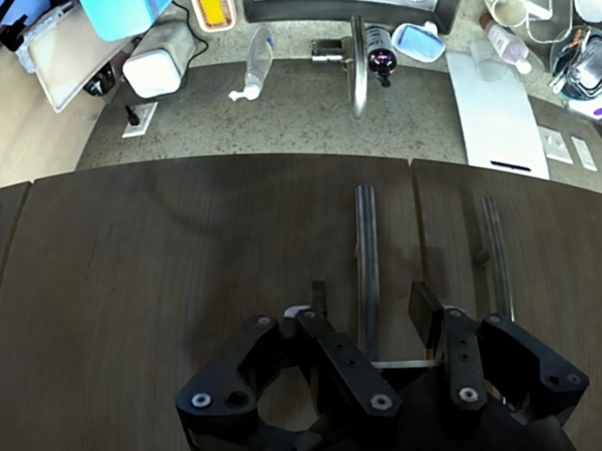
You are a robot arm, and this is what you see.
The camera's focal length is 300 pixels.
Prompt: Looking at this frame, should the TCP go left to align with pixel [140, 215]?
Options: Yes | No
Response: Yes

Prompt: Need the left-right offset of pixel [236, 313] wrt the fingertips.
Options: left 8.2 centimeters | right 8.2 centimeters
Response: left 8.2 centimeters

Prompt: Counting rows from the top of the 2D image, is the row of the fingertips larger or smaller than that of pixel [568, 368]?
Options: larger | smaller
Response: smaller

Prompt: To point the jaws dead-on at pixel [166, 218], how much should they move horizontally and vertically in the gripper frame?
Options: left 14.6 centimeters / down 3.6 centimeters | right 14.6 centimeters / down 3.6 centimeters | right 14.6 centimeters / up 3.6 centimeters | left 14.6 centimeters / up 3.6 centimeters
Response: left 14.6 centimeters / up 3.6 centimeters

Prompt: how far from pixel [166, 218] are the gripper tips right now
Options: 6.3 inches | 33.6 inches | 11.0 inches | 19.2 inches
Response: 6.3 inches

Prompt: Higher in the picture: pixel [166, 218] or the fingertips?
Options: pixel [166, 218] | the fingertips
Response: pixel [166, 218]

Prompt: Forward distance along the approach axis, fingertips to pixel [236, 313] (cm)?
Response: 1.4 centimeters.

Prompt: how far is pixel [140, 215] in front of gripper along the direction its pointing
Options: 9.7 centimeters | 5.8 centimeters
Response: 5.8 centimeters

